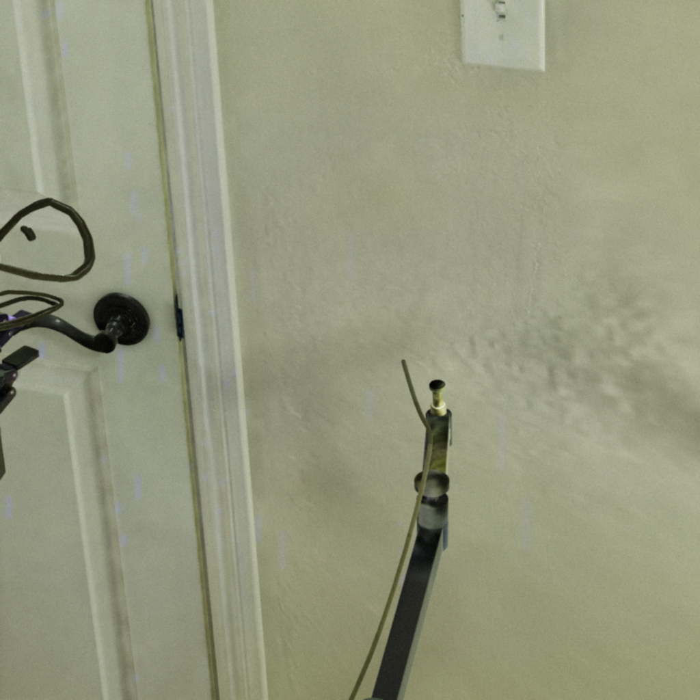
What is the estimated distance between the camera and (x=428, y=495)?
1.900m

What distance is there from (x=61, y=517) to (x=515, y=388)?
62.3cm

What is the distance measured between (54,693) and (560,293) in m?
0.952

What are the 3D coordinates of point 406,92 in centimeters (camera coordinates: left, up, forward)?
(-5.6, 25.4, 230.5)

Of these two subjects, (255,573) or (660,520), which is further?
(255,573)

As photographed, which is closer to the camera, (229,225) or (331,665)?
(229,225)

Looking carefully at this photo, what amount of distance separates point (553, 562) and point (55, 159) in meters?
0.698

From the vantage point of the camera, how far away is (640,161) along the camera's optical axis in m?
2.266

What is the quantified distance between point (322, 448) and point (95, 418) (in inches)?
11.01

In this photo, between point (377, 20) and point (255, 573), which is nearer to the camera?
point (377, 20)

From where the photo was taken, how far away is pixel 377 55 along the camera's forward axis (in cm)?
229.3

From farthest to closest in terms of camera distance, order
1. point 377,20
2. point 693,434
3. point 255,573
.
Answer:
point 255,573 → point 693,434 → point 377,20

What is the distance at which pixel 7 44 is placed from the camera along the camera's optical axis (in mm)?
2424

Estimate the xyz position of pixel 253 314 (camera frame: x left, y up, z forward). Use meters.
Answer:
(0.104, 0.039, 2.514)

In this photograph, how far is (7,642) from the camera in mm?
2920

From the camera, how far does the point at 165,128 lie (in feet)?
7.924

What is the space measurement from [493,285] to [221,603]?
0.590 m

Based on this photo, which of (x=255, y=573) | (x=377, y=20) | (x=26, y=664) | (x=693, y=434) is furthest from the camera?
(x=26, y=664)

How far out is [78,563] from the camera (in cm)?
280.4

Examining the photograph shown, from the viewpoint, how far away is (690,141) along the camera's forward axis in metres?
2.237

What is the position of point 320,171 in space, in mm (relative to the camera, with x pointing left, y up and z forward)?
(30, 183, 2387)

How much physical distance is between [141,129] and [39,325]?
260 mm

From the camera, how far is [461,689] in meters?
2.717
